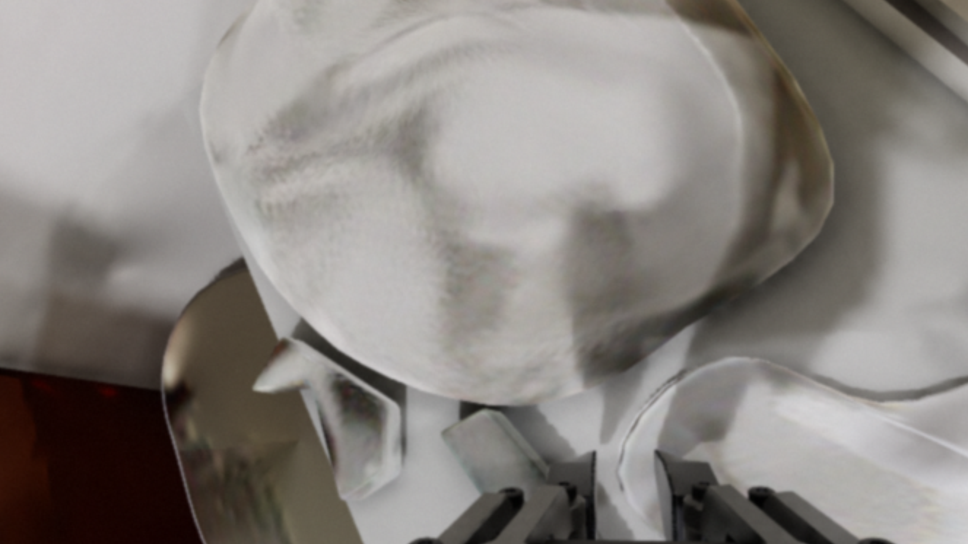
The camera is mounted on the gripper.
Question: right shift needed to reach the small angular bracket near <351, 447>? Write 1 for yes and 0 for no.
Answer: 0

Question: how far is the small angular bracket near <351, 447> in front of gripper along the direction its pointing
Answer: Around 0.022 m

